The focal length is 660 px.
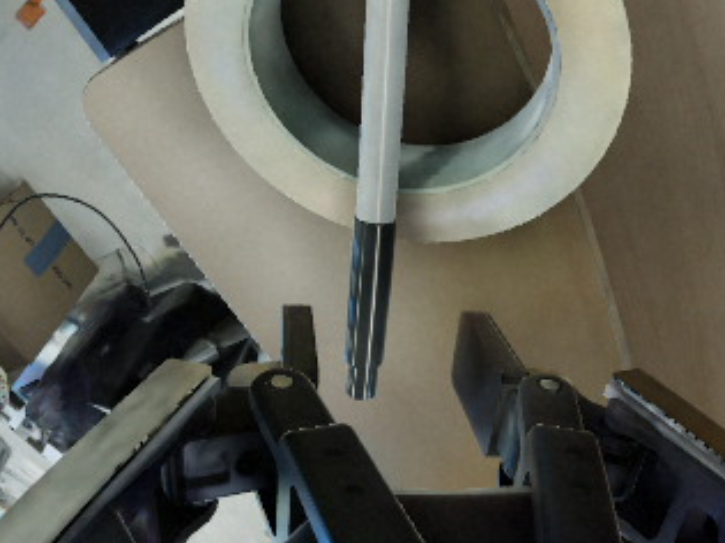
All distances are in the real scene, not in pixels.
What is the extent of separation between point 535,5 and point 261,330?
0.634ft

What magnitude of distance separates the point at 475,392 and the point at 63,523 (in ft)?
0.343

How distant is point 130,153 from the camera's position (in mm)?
231

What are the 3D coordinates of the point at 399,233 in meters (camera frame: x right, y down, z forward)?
(0.011, -0.011, 0.194)

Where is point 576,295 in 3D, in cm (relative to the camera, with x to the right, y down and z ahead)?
(7.4, 0.7, 22.2)

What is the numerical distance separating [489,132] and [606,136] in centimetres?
4.3

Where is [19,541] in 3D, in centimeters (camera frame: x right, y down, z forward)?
(-4.3, 3.4, 7.1)

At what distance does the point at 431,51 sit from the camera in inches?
7.08

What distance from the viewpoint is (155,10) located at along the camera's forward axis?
206 mm

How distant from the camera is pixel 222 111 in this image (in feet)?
0.592

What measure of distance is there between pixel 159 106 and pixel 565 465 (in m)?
0.177

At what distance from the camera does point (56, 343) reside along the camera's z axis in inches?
73.47

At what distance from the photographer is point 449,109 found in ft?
0.625

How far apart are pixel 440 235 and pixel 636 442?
8.6 cm

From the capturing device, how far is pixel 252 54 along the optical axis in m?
0.168

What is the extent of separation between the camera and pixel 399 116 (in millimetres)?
168

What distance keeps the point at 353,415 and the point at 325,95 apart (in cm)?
16.0

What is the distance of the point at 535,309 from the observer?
0.231m
